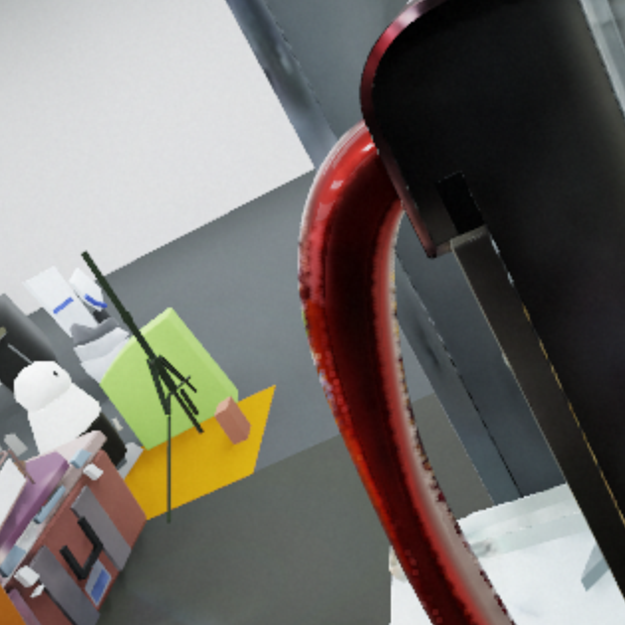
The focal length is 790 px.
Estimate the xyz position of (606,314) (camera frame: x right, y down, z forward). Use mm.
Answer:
(46, 0, 122)

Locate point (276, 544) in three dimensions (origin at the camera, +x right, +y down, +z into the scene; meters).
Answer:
(-0.086, 0.582, 1.975)

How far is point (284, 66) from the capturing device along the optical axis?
0.89m

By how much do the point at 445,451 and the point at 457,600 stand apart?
184.7cm

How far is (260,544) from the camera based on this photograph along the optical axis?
6.603 ft

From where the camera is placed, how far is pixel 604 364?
4.93 inches

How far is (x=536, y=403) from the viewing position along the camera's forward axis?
12.4 cm

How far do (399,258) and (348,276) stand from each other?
0.84 metres

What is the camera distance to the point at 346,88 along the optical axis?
2.968 ft

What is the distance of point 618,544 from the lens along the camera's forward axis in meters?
0.13

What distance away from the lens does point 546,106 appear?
112mm

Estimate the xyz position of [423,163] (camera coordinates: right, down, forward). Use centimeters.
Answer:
(1.6, -2.2, 11.5)

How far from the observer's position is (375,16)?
2.873ft

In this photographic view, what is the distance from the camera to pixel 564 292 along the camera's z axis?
12.1 centimetres
